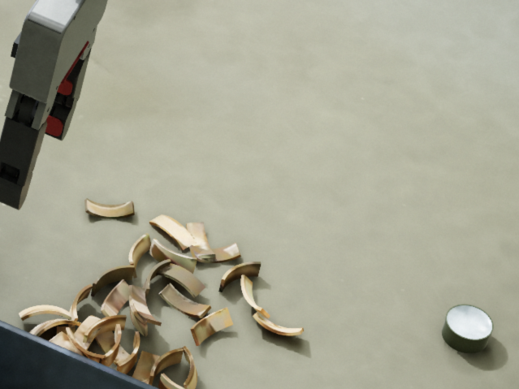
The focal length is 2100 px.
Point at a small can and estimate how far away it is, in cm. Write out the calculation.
Position in the image: (464, 338)
Endpoints: (445, 321), (489, 336)
Size in pixels = √((489 - 445)² + (336 - 321)²) = 46 px
True size ≈ 5.8 cm
Depth = focal length × true size / size in pixels = 2100 × 5.8 / 46 = 264.8 cm
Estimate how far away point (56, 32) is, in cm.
220.9
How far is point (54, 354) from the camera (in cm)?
237.2
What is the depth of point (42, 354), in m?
2.376
